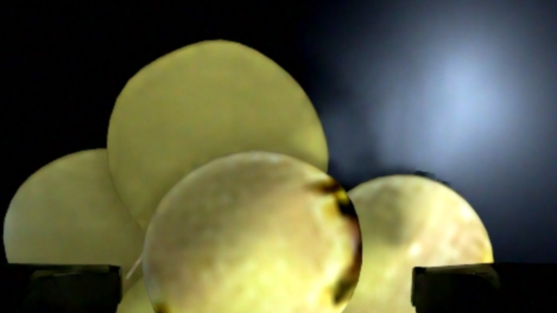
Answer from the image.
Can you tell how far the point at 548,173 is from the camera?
10.4 cm
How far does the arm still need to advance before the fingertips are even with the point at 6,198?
1.1 cm
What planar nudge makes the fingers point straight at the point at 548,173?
4.8 cm right and 1.2 cm up
